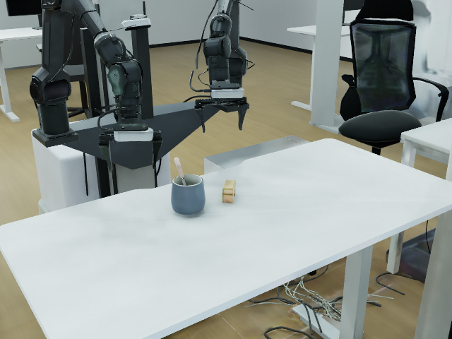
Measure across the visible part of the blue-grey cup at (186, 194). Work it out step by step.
True size ~ 8.9 cm
Edges: (170, 194), (204, 194)
Size in pixels = 204 - 170 = 34 px
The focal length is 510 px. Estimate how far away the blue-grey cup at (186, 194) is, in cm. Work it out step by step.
Depth = focal length * true size / size in pixels = 510 * 8.9 / 34 = 133.5 cm
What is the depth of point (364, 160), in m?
1.708
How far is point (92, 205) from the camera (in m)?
1.422
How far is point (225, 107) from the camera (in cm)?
173.3
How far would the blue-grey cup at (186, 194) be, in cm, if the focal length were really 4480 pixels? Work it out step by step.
Depth = focal length * true size / size in pixels = 4480 * 8.9 / 34 = 1172.7 cm
